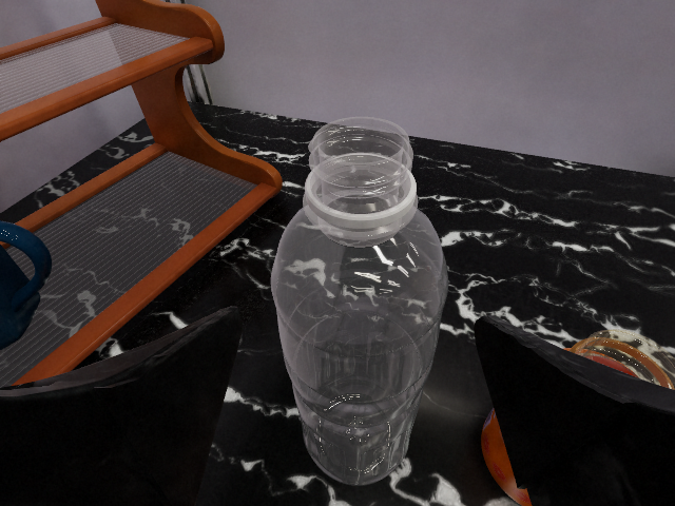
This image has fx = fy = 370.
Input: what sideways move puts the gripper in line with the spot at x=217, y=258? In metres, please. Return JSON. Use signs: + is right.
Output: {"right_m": -0.126}
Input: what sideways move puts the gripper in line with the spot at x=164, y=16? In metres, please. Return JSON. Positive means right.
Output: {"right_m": -0.166}
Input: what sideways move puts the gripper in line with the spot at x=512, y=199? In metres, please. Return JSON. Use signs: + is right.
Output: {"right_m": 0.172}
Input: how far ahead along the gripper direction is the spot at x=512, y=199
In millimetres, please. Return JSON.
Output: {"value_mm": 246}
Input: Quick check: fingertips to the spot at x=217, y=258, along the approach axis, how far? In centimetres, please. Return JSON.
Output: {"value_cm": 15.7}
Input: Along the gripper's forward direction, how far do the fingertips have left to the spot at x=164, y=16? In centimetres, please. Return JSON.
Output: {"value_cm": 28.4}
